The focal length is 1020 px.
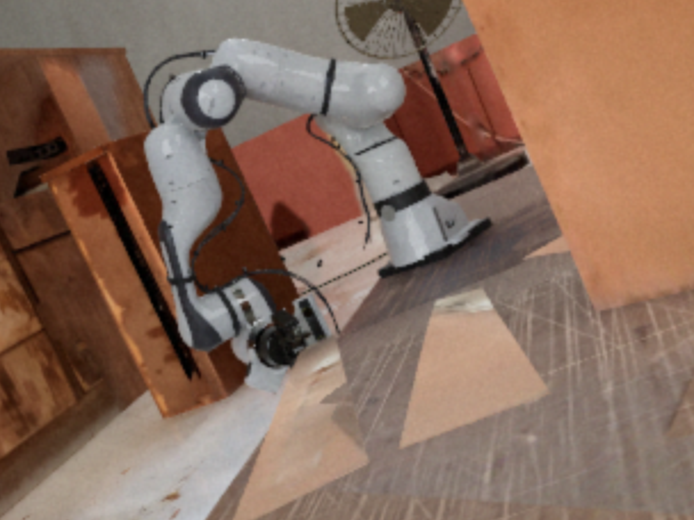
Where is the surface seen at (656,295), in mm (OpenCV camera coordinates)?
(346, 40, 1131)

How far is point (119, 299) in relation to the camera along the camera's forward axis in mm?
2269

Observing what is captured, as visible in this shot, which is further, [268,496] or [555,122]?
[555,122]

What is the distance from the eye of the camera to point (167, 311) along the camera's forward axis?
223.0 cm

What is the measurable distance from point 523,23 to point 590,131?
0.136m

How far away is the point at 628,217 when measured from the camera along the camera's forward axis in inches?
44.03

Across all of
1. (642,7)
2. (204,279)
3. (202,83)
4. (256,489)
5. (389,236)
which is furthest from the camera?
(204,279)

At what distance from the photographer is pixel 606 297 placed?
46.07 inches

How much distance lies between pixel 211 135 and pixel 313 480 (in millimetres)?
1660

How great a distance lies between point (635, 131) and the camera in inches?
42.47

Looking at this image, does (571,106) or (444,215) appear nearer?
(571,106)

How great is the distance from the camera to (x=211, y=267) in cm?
236.8

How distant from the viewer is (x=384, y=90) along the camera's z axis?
192.3 centimetres

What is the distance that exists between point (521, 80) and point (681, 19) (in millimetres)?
191

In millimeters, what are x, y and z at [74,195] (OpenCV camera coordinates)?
(-592, -140, 2235)

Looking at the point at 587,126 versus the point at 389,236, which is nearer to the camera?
the point at 587,126

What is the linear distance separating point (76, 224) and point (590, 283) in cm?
139.2

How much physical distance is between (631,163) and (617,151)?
0.063 ft

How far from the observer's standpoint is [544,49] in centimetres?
110.8

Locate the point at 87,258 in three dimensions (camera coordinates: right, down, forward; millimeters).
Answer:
(-573, -1, 2269)

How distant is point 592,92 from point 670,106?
8.6 centimetres

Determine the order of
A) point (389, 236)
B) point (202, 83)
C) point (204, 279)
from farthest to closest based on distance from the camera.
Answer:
point (204, 279) → point (389, 236) → point (202, 83)

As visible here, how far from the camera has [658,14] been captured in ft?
3.352
